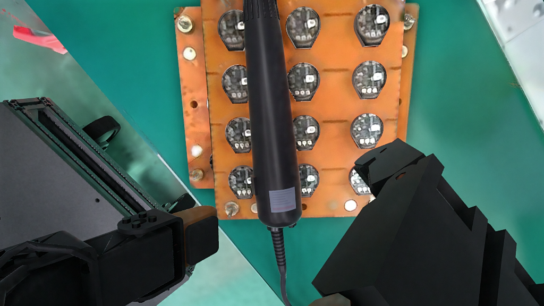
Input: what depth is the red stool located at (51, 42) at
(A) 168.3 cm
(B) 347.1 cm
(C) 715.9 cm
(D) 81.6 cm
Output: D
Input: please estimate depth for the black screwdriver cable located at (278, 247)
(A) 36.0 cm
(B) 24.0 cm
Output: B
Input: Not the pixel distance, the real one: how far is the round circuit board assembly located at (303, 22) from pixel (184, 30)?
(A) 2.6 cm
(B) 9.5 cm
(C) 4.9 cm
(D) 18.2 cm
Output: B
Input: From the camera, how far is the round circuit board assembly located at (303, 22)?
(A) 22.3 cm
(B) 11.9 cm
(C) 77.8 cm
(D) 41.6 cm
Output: A
